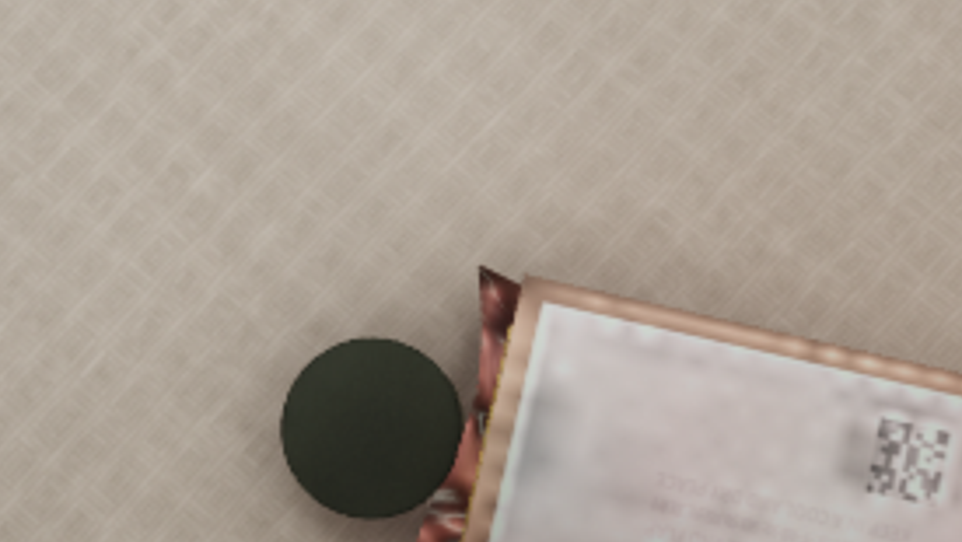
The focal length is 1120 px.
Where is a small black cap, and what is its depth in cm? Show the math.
Pixel: (400, 428)
Edge pixels: (307, 493), (437, 363)
Size in pixels = √((437 - 307)² + (493 - 363)²) = 184 px
True size ≈ 3.1 cm
Depth = focal length · true size / size in pixels = 1120 · 3.1 / 184 = 18.9 cm
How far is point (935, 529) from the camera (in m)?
0.18
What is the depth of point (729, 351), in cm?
18.1
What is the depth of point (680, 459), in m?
0.18
